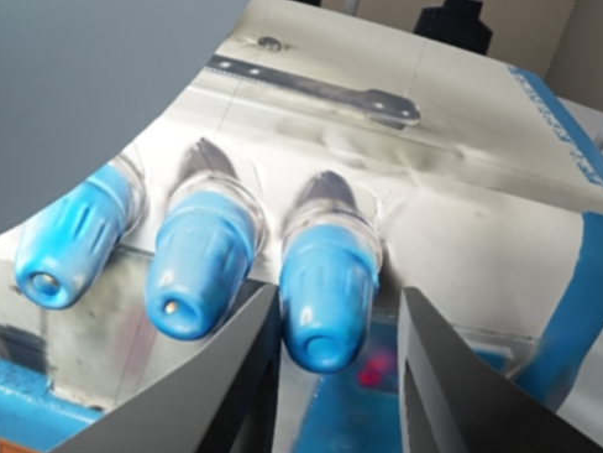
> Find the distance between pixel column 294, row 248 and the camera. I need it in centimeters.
Roughly 12.9 centimeters.
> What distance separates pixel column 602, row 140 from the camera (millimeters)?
Roughly 222 millimeters.
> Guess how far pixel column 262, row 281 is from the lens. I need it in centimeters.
Roughly 15.5 centimeters.
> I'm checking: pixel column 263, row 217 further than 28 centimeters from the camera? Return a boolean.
False
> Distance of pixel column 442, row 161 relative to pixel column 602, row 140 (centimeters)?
Roughly 12.6 centimeters.
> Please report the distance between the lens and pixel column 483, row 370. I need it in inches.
Roughly 2.9 inches.
